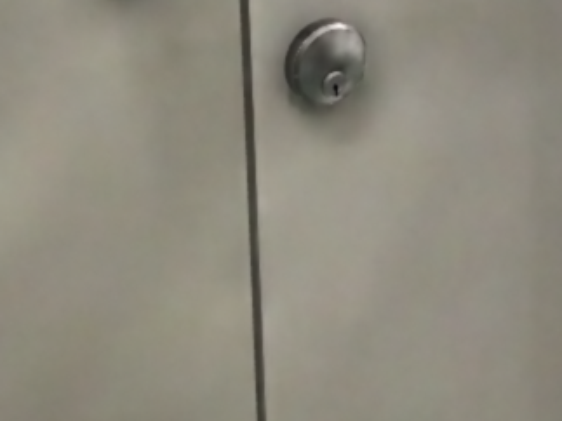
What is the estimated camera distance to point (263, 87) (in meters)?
0.894

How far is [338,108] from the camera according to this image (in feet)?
2.986

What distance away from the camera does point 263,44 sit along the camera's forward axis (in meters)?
0.888

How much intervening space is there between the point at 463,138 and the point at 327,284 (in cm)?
5.9

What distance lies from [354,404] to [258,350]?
4.1 cm

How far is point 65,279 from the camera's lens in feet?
2.897

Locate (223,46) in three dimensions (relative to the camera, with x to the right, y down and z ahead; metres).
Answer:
(-0.016, -0.046, 0.881)

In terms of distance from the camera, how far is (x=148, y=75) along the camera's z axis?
0.872m

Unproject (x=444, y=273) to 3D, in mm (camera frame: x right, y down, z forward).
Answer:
(49, 19, 954)

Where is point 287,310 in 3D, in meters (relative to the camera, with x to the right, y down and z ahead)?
(0.002, 0.029, 0.928)

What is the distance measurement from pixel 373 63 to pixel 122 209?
8.6 cm

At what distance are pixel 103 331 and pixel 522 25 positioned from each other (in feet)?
0.506

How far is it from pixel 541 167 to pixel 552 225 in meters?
0.021

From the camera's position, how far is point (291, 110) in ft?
2.958

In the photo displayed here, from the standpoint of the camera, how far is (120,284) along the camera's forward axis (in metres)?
0.894

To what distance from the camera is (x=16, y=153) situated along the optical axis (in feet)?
2.818

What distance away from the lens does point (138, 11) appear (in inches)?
33.93
